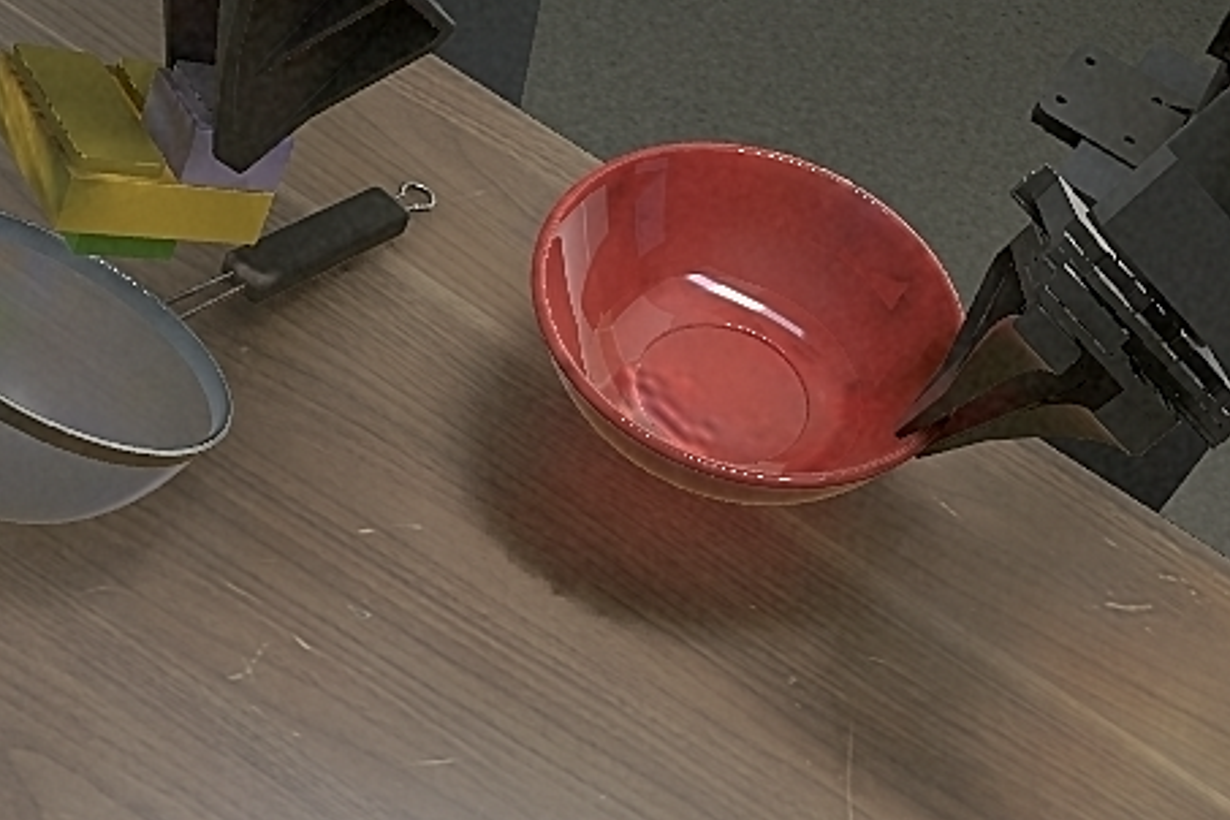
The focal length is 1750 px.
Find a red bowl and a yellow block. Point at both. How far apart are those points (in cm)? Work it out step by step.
Red bowl: pixel (718, 302), depth: about 69.2 cm
Yellow block: pixel (109, 202), depth: about 50.5 cm
Gap across the image: about 17.5 cm
Depth gap = 69.2 - 50.5 = 18.7 cm
Straight-line distance = sqrt(gap across the image^2 + depth gap^2) = sqrt(17.5^2 + 18.7^2) = 25.6 cm
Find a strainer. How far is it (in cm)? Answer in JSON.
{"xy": [31, 384], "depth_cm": 63.4}
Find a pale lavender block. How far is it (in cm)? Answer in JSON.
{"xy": [172, 109], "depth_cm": 51.3}
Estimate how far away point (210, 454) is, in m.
0.646
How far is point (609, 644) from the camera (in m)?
0.645
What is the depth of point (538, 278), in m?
0.610
